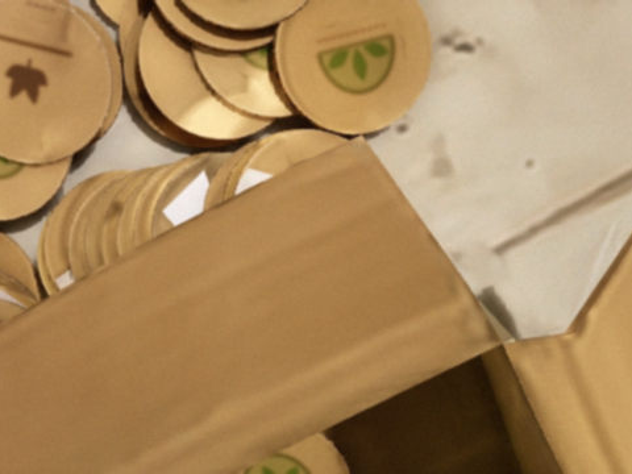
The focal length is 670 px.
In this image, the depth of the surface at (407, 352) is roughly 15 centimetres.
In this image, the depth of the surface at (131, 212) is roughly 23 centimetres.
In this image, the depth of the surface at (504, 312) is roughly 25 centimetres.
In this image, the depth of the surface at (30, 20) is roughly 23 centimetres.
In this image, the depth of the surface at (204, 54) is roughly 23 centimetres.
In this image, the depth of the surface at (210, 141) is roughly 24 centimetres.
